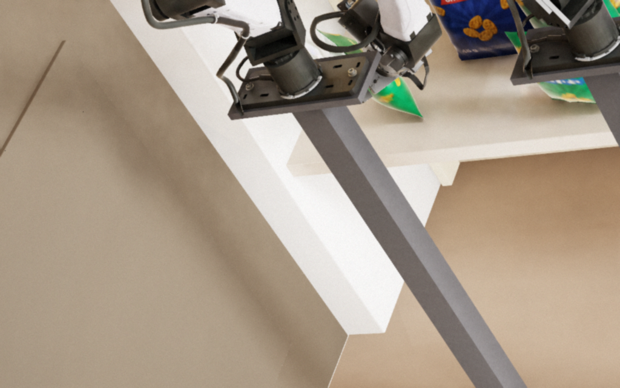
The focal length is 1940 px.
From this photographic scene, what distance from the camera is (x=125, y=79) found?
310.2 centimetres

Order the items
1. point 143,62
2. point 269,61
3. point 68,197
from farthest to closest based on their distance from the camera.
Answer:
point 143,62 > point 68,197 > point 269,61

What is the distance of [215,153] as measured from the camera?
328.9 cm

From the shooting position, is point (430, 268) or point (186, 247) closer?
point (430, 268)

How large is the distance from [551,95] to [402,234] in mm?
331

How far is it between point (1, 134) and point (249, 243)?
0.634 meters

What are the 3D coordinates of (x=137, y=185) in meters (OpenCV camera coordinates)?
(-0.275, -0.014, 3.089)

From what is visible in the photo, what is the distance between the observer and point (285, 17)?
2675 mm

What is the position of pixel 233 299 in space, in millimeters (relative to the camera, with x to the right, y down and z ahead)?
(-129, 179, 3282)

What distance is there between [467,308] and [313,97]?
20.83 inches

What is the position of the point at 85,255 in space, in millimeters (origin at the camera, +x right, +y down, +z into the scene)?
(-343, 94, 2970)

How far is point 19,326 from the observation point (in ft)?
9.292

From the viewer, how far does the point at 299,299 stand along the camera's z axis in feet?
11.372

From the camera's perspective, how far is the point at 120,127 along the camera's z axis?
10.059ft

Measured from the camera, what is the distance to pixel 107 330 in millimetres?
2999

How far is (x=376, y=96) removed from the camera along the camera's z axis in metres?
3.155

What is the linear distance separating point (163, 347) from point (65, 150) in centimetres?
37.7

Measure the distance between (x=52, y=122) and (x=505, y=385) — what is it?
85.1cm

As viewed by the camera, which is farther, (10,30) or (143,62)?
(143,62)

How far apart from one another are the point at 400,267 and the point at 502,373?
29.7 cm

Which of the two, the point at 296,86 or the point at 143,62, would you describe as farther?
the point at 143,62

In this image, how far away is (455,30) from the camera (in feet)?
10.523

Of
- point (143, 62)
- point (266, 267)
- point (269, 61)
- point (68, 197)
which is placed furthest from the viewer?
point (266, 267)
